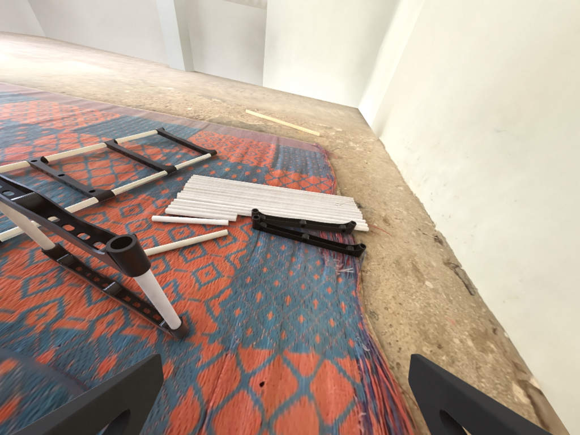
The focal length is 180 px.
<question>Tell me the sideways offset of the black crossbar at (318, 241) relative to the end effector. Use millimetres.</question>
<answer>right 74 millimetres</answer>
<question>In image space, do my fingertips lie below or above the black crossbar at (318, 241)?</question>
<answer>below</answer>
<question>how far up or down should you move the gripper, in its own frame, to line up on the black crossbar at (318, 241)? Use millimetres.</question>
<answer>down 61 millimetres</answer>
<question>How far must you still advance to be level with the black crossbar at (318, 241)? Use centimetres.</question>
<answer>38.2 centimetres</answer>
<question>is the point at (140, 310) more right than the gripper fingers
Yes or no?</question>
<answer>no</answer>
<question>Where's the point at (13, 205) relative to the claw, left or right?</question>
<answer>left</answer>
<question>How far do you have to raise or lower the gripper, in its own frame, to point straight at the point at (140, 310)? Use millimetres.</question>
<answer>down 126 millimetres</answer>
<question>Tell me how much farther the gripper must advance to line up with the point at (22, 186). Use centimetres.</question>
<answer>13.0 centimetres</answer>
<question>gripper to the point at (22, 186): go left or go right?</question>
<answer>left</answer>
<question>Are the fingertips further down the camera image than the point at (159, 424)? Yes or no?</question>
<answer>no</answer>
